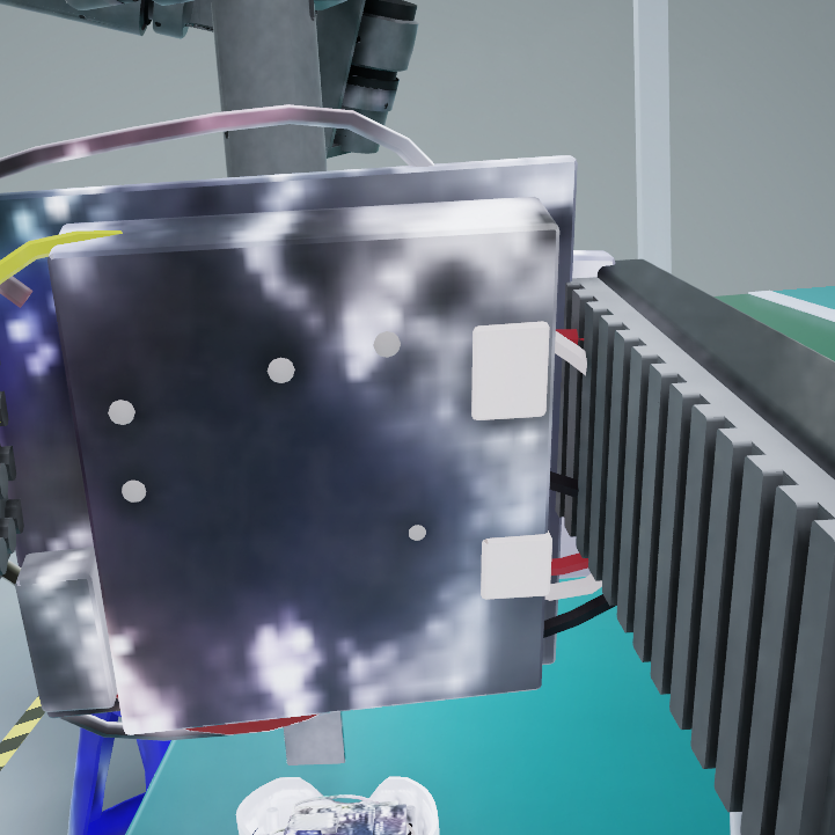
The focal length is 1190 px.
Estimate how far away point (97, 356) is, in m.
0.094
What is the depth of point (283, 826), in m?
0.564
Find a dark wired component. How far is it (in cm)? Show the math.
Position in the image: (234, 492)
Edge pixels: (249, 108), (343, 711)
Span in the image = √((343 − 249)² + (711 − 108)²) = 610 px
Physical span ≈ 5.3 cm
Distance = focal length × physical span ÷ span in the image = 1190 × 5.3 ÷ 610 = 10.3 cm
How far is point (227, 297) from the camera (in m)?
0.093
